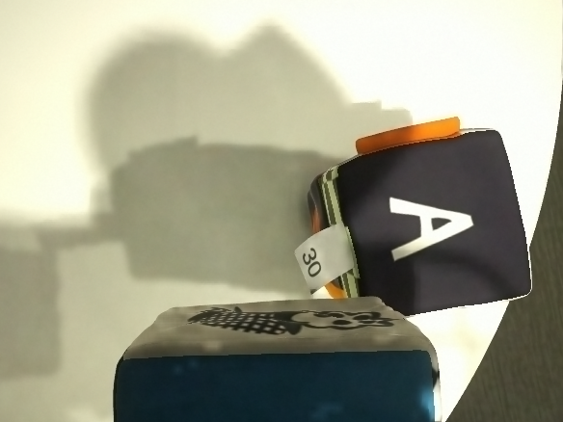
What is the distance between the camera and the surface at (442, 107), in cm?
about 42.8 cm
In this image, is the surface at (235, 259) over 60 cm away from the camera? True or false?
false
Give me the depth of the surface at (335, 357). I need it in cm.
about 14.3 cm
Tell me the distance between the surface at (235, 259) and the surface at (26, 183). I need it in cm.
about 15.4 cm
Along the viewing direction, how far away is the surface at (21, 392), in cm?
about 41.9 cm
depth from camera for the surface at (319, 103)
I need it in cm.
about 42.7 cm
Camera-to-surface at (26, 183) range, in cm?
about 42.2 cm
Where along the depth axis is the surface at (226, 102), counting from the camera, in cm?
about 42.6 cm
